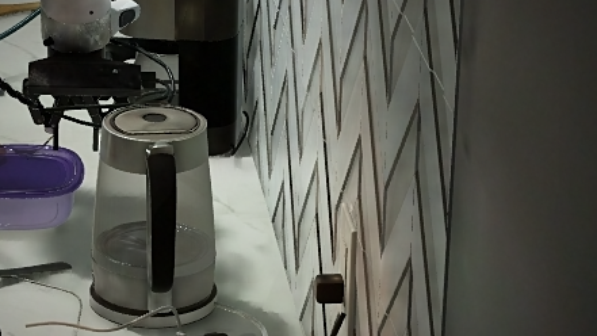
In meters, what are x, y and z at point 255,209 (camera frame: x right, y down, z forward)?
(-0.058, 0.056, 3.240)

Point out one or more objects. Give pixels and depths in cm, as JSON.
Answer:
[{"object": "grey metallic utensil", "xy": [39, 267], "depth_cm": 303.0}, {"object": "wooden spatula", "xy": [10, 8], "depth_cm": 396.0}, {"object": "glass electric kettle", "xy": [160, 233], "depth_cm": 278.6}, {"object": "purple lid", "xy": [11, 178], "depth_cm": 317.2}, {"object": "purple container", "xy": [45, 210], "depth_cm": 313.6}]

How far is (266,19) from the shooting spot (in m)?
3.220

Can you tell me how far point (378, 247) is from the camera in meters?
2.300

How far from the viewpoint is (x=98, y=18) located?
9.860 feet

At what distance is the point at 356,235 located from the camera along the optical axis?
7.978ft

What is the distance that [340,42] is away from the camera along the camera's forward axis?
2.523 m

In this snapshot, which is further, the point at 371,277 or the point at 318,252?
the point at 318,252

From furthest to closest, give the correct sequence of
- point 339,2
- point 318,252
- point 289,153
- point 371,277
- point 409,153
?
1. point 289,153
2. point 318,252
3. point 339,2
4. point 371,277
5. point 409,153

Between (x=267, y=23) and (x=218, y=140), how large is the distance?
0.258 metres

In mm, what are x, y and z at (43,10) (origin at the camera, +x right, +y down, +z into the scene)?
(-318, -197, 3012)

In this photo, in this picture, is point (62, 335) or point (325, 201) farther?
point (62, 335)

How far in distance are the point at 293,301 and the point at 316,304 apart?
214mm

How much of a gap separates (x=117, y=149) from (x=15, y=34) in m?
1.078

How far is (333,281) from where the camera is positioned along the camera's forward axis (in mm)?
2478

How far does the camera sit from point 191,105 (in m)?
3.377

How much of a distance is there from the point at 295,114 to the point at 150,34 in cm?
48.4

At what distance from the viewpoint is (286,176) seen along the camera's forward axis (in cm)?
303.0
